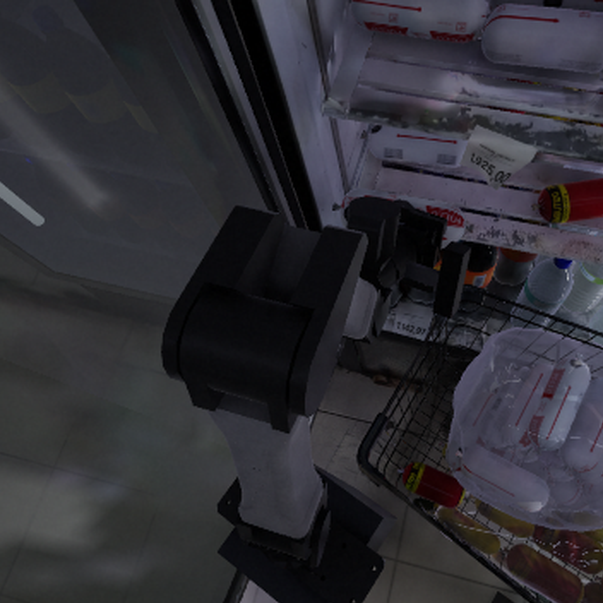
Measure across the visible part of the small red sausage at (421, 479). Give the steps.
True size ~ 13.9 cm
Opposite edges: (399, 469), (463, 498)
Apparent size = sqrt((463 - 399)**2 + (498 - 469)**2) = 70 px
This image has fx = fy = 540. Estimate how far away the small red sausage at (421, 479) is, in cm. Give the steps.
Distance = focal length * true size / apparent size = 540 * 13.9 / 70 = 107.2 cm
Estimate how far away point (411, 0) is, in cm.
70.4
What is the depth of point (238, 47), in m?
0.51
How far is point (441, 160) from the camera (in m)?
0.92
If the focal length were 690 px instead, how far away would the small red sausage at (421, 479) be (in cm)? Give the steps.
Distance = focal length * true size / apparent size = 690 * 13.9 / 70 = 137.0 cm
